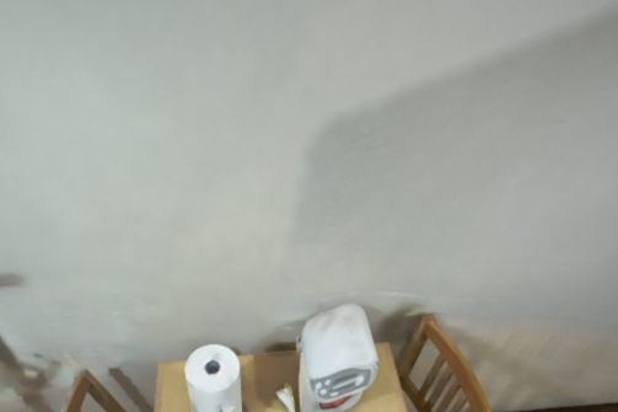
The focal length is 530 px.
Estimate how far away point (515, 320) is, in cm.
173.7
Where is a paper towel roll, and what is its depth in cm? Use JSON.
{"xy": [204, 378], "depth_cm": 134.5}
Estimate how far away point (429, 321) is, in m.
1.652
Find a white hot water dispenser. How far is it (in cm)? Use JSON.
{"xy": [331, 341], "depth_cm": 145.2}
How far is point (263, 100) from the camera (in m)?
1.095
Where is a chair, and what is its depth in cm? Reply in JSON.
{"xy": [434, 333], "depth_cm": 163.7}
